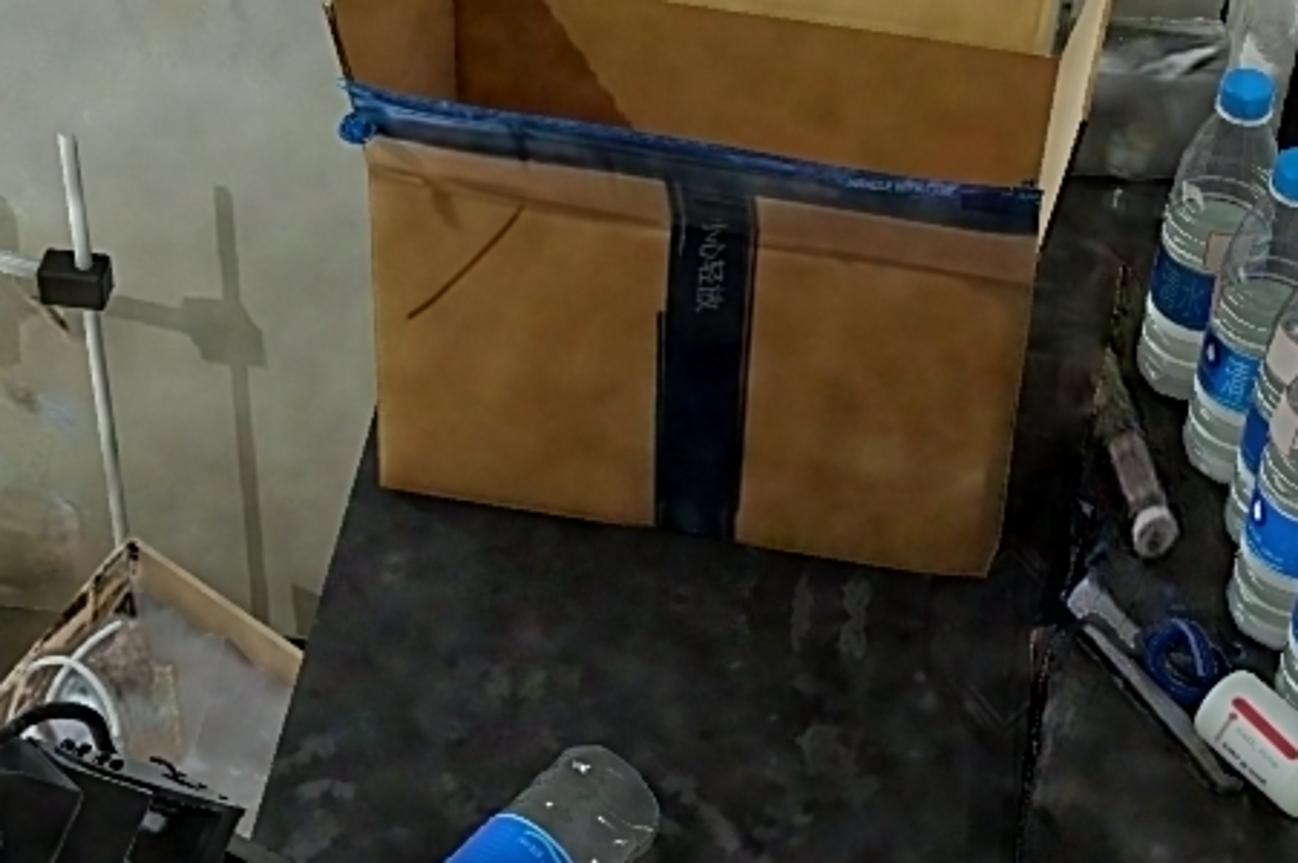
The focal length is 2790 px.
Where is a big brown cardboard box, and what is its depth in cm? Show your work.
Position in the image: (752, 211)
Endpoints: (354, 112), (1053, 222)
Apparent size = √((1053 − 354)² + (222 − 112)²) = 708 px
Real size ≈ 34.4 cm
Depth = focal length × real size ÷ apparent size = 2790 × 34.4 ÷ 708 = 135.6 cm
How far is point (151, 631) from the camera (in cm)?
222.8
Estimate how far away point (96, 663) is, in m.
2.208
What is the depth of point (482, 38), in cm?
158.9
